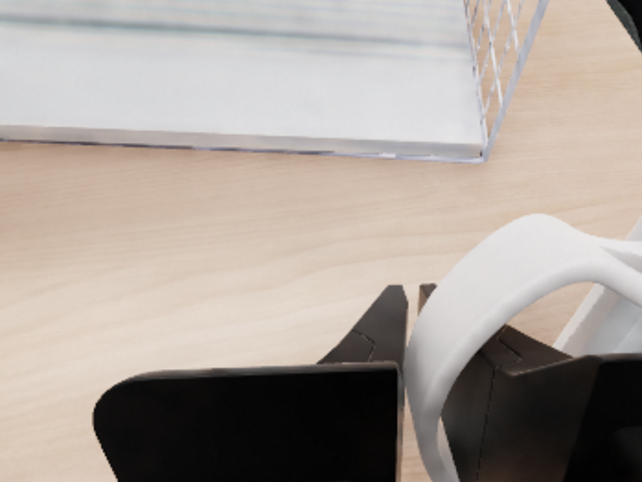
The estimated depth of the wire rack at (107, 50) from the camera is 0.287 metres.
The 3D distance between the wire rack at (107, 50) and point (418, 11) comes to 0.191 metres.
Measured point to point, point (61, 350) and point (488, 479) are 0.197 metres apart.
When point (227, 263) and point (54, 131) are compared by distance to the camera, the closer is point (227, 263).
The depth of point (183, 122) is 0.251 metres.
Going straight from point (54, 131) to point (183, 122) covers 0.066 metres.
